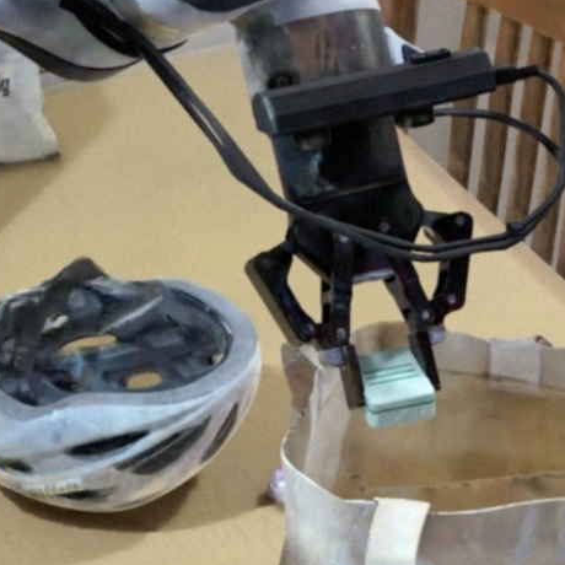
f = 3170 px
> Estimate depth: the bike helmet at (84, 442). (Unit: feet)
7.7
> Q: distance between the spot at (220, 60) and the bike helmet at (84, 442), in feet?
2.7
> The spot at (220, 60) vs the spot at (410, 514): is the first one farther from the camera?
Yes.
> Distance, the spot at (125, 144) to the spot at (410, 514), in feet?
4.0
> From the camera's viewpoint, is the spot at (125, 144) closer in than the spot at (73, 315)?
No.
